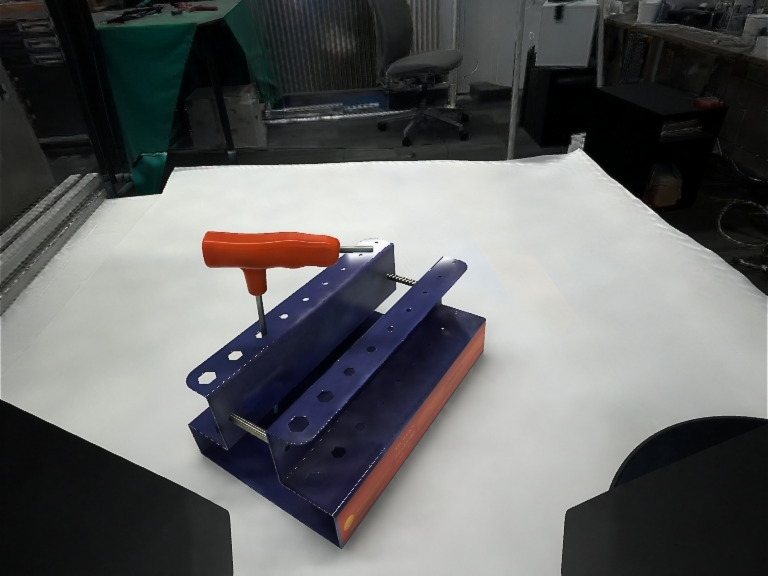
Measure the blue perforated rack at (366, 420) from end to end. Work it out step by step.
True size ≈ 19.4 cm
Endpoints: (248, 485), (398, 276)
Size in the image = sqrt((398 - 248)^2 + (485 - 276)^2) = 257 px
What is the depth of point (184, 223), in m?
0.622
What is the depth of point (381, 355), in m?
0.287
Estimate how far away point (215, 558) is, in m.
0.066
